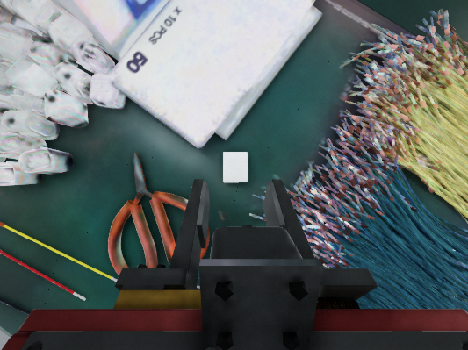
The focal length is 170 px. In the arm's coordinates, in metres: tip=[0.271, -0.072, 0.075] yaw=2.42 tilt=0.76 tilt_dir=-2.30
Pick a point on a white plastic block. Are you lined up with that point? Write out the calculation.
White plastic block: pixel (232, 163)
Spot straight below the gripper: (234, 192)
Error right in the picture ≈ -0.003 m
Error up in the picture ≈ 0.026 m
Picture right, in the arm's axes = (cos(yaw), sin(yaw)) = (cos(2.42), sin(2.42)) = (-0.751, 0.661)
Picture up, in the arm's axes = (-sin(yaw), cos(yaw)) = (-0.661, -0.751)
Move = error right × picture right + error up × picture up = -0.003 × (-0.751, 0.661) + 0.026 × (-0.661, -0.751) = (-0.015, -0.022) m
Goal = tip + move = (0.271, -0.072) + (-0.015, -0.022) = (0.256, -0.094) m
Distance to move = √((-0.015)² + (-0.022)²) = 0.027 m
Lined up (within 0.02 m)? 0.027 ≥ 0.02, so no
